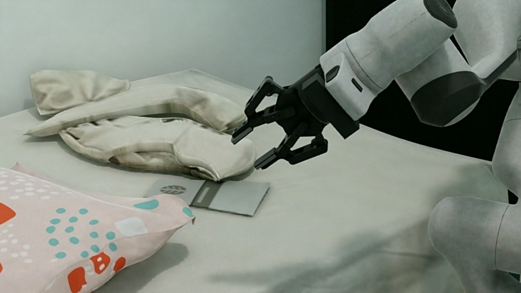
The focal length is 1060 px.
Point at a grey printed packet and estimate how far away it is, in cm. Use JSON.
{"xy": [208, 191], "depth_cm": 187.9}
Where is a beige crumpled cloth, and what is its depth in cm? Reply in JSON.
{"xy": [76, 96], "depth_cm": 223.7}
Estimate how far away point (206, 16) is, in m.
2.63
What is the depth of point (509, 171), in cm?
176.9
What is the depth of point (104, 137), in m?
2.02
